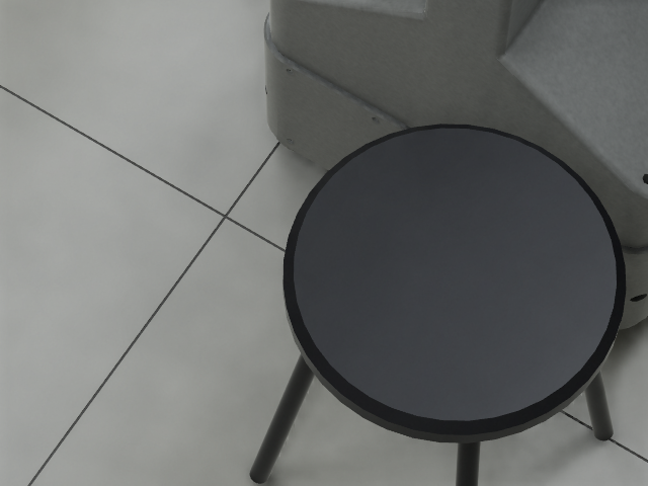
[INFO] the surface at x=641, y=346 vs the stool near x=411, y=268 nearer: the stool near x=411, y=268
[INFO] sensor-to-surface at x=617, y=7 distance: 2.5 m
[INFO] viewer distance to the surface at x=49, y=0: 3.1 m
[INFO] sensor-to-surface at x=605, y=319 distance: 2.4 m
